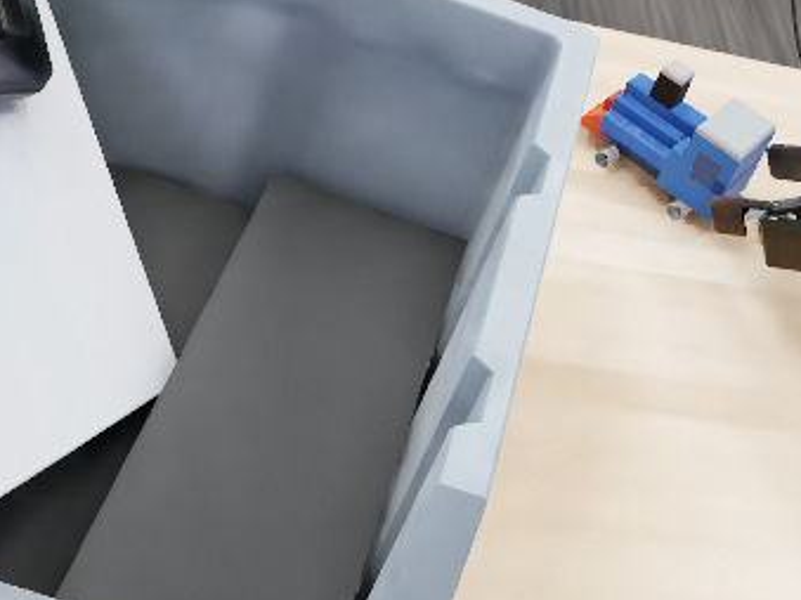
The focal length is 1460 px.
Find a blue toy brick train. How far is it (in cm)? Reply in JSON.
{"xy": [665, 150], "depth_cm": 87.0}
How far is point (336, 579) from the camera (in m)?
0.57
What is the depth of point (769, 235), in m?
0.79
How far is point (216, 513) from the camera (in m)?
0.57
